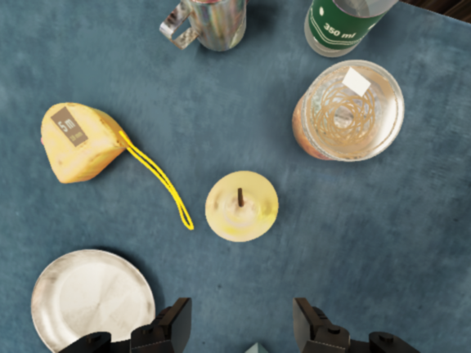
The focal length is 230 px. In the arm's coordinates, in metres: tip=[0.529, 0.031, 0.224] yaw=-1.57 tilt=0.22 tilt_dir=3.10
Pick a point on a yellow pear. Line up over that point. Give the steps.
Yellow pear: pixel (229, 210)
Going straight down, the gripper lands at: (245, 240)
Error right in the picture ≈ -0.010 m
Error up in the picture ≈ 0.054 m
Picture right, in the arm's axes = (cos(yaw), sin(yaw)) = (cos(-1.57), sin(-1.57)) = (0.001, -1.000)
Picture up, in the arm's axes = (-sin(yaw), cos(yaw)) = (1.000, 0.001)
Move = error right × picture right + error up × picture up = -0.010 × (0.001, -1.000) + 0.054 × (1.000, 0.001) = (0.054, 0.010) m
New position = tip + move = (0.529, 0.031) + (0.054, 0.010) = (0.583, 0.041) m
Length of the move = √(0.054² + 0.010²) = 0.055 m
Lined up to begin with (within 0.02 m)? 0.055 ≥ 0.02, so no
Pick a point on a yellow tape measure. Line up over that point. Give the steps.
Yellow tape measure: pixel (74, 131)
Going straight down, the gripper lands at: (245, 240)
Error right in the picture ≈ -0.166 m
Error up in the picture ≈ 0.118 m
Picture right, in the arm's axes = (cos(yaw), sin(yaw)) = (cos(-1.57), sin(-1.57)) = (0.001, -1.000)
Picture up, in the arm's axes = (-sin(yaw), cos(yaw)) = (1.000, 0.001)
Move = error right × picture right + error up × picture up = -0.166 × (0.001, -1.000) + 0.118 × (1.000, 0.001) = (0.118, 0.166) m
New position = tip + move = (0.529, 0.031) + (0.118, 0.166) = (0.647, 0.197) m
Length of the move = √(0.118² + 0.166²) = 0.204 m
Lined up to begin with (within 0.02 m)? 0.204 ≥ 0.02, so no
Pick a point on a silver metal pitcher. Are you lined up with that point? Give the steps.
Silver metal pitcher: pixel (213, 24)
Going straight down, the gripper lands at: (245, 240)
Error right in the picture ≈ -0.026 m
Error up in the picture ≈ 0.205 m
Picture right, in the arm's axes = (cos(yaw), sin(yaw)) = (cos(-1.57), sin(-1.57)) = (0.001, -1.000)
Picture up, in the arm's axes = (-sin(yaw), cos(yaw)) = (1.000, 0.001)
Move = error right × picture right + error up × picture up = -0.026 × (0.001, -1.000) + 0.205 × (1.000, 0.001) = (0.205, 0.026) m
New position = tip + move = (0.529, 0.031) + (0.205, 0.026) = (0.734, 0.057) m
Length of the move = √(0.205² + 0.026²) = 0.207 m
Lined up (within 0.02 m)? 0.207 ≥ 0.02, so no
